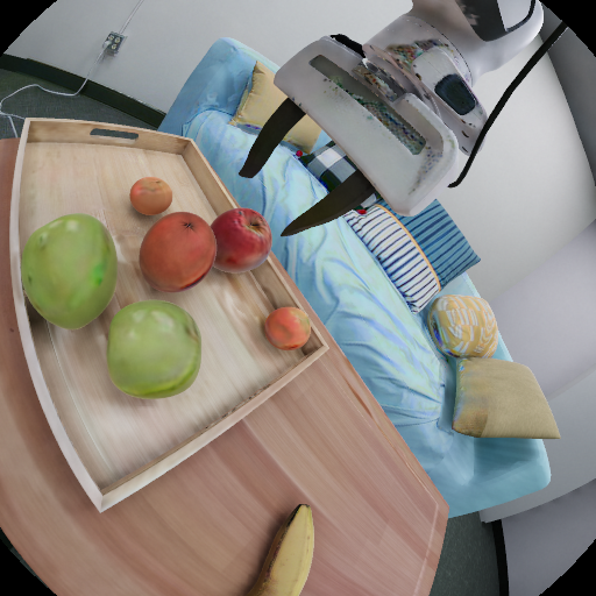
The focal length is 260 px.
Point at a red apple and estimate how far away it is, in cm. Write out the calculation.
Pixel: (239, 255)
Edge pixels: (239, 208), (244, 272)
Size in the image = √((244 - 239)² + (272 - 208)²) = 64 px
Real size ≈ 7.3 cm
Distance = focal length · real size / size in the image = 260 · 7.3 / 64 = 29.7 cm
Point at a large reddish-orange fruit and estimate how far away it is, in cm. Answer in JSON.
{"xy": [191, 243], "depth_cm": 20.3}
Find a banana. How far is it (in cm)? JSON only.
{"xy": [284, 558], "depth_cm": 13.6}
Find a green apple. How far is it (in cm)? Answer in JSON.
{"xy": [64, 260], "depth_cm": 11.1}
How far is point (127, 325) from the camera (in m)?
0.134
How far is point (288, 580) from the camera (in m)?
0.119
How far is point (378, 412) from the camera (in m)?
0.381
